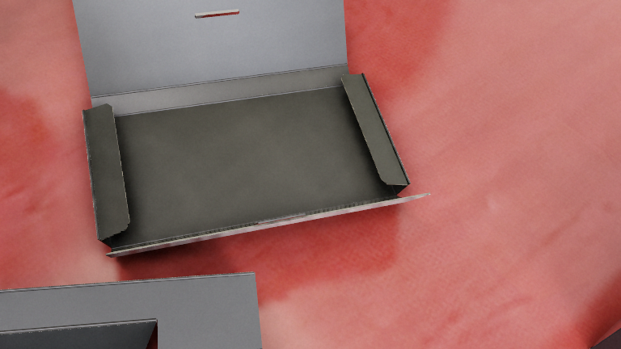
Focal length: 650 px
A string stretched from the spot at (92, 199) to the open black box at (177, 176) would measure 2.0 inches.
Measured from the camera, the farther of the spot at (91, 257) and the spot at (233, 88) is the spot at (233, 88).
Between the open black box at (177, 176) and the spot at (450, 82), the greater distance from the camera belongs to the spot at (450, 82).
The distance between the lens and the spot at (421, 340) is 13.8 inches.
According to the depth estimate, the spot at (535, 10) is 20.4 inches from the camera.
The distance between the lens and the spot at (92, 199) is 14.2 inches.
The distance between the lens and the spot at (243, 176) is 15.5 inches.
